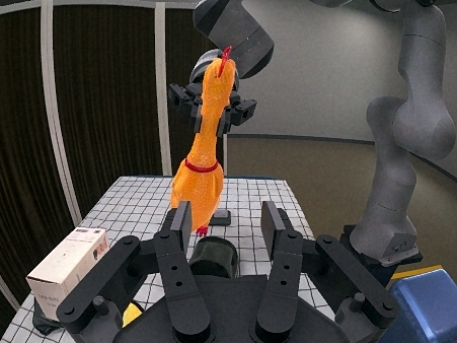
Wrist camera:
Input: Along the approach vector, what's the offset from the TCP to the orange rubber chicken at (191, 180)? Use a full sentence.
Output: Counting only the direction the gripper points, the orange rubber chicken is ahead of the jaw tips by 14.2 cm.
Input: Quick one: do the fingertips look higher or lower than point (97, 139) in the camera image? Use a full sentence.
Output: In the camera image, the fingertips appear lower than point (97, 139).
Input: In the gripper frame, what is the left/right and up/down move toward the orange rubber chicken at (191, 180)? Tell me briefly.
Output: The gripper should go 4.2 cm left and 3.3 cm down.
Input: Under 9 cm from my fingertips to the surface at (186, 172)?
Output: No.
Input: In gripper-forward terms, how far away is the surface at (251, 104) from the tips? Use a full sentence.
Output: The forward distance from the fingertips along the approach axis to the surface at (251, 104) is 20.2 cm.
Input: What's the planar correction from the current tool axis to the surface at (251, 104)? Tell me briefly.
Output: It's 3.9 cm right and 5.7 cm up.
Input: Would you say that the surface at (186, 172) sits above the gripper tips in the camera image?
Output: Yes.
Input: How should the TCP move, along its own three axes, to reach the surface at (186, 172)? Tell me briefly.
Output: Shift 4.7 cm left, 2.4 cm down and 14.6 cm forward.
